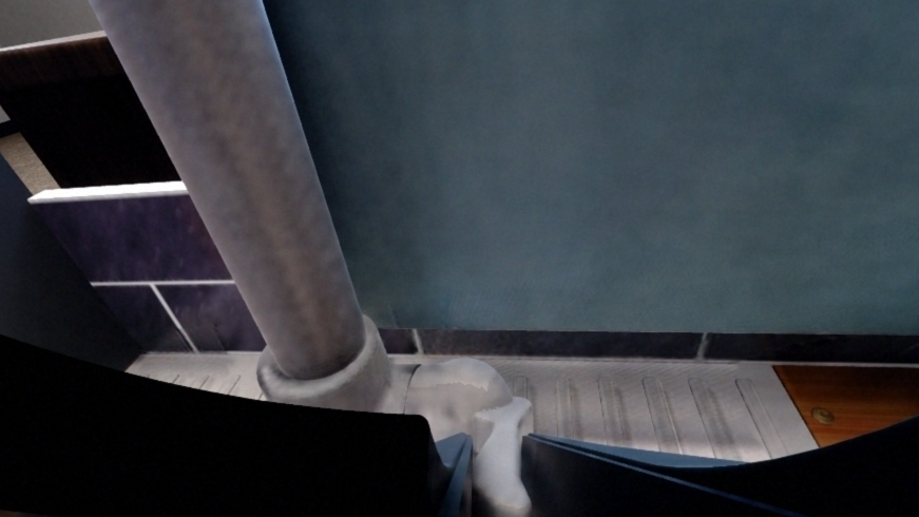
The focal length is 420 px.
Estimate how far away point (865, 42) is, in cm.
8.0
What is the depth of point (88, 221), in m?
0.188
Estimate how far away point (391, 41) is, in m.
0.090
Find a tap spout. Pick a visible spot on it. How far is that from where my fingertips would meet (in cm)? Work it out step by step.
Where the fingertips would meet: pixel (493, 451), depth: about 9.5 cm
Tap spout: pixel (187, 32), depth: about 6.5 cm
Forward = object depth - fingertip depth = 6.5 - 9.5 = -3.0 cm
Right of the fingertips: about -5.0 cm
Down from the fingertips: about -7.8 cm
Total distance = sqrt(forward^2 + right^2 + down^2) = sqrt((-3.0)^2 + (-5.0)^2 + (-7.8)^2) = 9.7 cm
